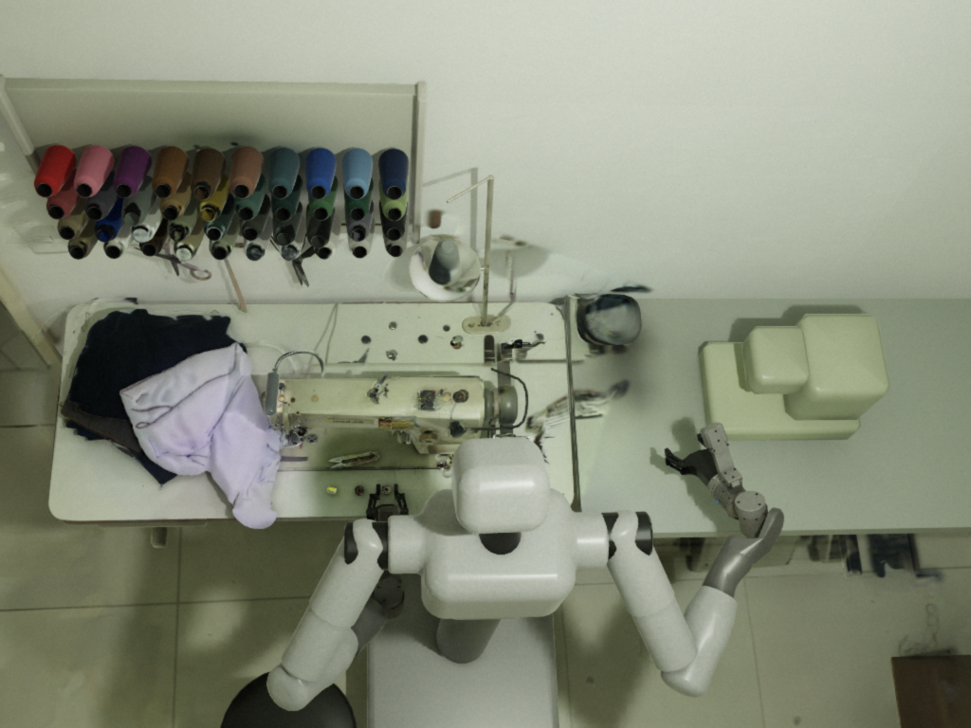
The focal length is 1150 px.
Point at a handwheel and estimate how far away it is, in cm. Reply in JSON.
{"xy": [507, 413], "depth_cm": 240.8}
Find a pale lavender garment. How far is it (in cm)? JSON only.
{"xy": [175, 422], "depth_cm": 247.5}
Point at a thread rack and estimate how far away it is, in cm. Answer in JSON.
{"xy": [82, 129], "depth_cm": 196.8}
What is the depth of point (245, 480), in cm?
245.6
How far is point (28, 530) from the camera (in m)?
3.212
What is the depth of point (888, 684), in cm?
323.8
